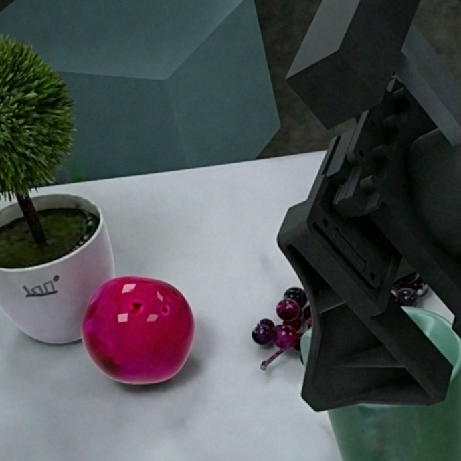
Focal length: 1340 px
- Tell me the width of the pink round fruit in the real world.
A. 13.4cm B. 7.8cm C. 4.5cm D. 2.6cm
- B.
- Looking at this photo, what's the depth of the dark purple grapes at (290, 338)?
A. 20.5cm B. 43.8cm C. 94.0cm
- C.
